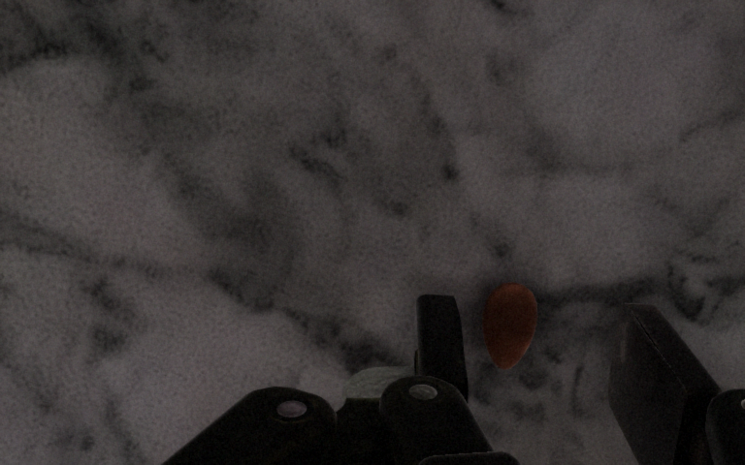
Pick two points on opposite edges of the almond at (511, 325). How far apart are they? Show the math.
True size ≈ 1.1 cm
Edges: (482, 325), (536, 325)
Apparent size = 536 − 482 = 54 px
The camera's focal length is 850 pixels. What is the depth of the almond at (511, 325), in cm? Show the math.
Depth = focal length × true size ÷ apparent size = 850 × 1.1 ÷ 54 = 17.3 cm
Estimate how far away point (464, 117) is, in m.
0.17
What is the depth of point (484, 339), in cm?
17.8
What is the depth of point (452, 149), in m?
0.17
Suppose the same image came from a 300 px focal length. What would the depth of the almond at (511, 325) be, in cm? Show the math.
Depth = focal length × true size ÷ apparent size = 300 × 1.1 ÷ 54 = 6.1 cm
